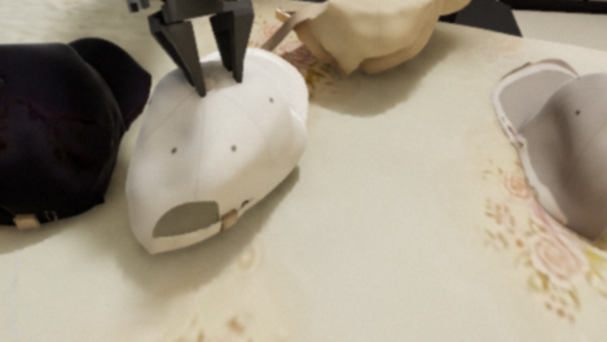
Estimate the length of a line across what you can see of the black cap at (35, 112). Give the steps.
Physical size ≈ 17.3 cm
Edge pixels: (30, 42), (43, 224)
Apparent size = √((43 - 30)² + (224 - 42)²) = 182 px
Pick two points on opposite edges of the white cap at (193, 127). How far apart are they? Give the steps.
Physical size ≈ 14.4 cm
Edge pixels: (156, 85), (258, 201)
Apparent size = √((258 - 156)² + (201 - 85)²) = 154 px
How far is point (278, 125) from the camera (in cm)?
49.3
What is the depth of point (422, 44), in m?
0.714
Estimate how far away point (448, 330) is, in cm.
48.2
